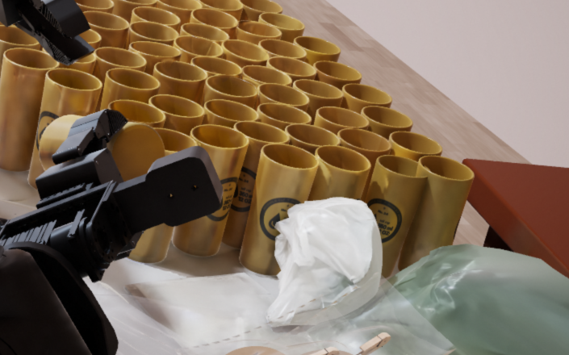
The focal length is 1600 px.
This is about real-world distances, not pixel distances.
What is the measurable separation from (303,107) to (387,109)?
0.122 metres

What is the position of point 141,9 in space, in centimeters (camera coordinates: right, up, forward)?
(-19.2, 22.7, 215.3)

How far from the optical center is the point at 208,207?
120.9 cm

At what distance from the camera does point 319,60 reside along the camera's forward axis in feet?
7.060

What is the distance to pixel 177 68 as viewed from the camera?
198.9 cm

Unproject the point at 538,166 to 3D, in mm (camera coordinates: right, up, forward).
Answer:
(343, 15, 2157)

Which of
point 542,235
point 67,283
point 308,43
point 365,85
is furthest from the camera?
point 308,43

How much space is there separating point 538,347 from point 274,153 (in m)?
0.391

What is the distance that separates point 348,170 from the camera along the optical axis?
5.845ft

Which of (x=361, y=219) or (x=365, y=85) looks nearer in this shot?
(x=361, y=219)

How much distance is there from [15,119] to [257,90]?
0.973ft

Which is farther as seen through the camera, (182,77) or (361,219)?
(182,77)

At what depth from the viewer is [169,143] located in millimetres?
1770

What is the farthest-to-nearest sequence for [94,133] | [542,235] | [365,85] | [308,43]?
[308,43] > [365,85] > [542,235] > [94,133]

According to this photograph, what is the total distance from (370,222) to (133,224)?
1.711 feet

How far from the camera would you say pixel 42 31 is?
5.285 ft

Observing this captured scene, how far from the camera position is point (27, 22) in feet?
5.336

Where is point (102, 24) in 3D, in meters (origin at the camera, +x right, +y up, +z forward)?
(-0.240, 0.201, 2.101)

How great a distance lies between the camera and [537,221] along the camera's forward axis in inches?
77.74

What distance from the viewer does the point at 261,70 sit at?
2045mm

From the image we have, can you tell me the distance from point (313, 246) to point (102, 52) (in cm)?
44.3

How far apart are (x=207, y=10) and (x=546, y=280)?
2.406 feet

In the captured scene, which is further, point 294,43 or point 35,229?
point 294,43
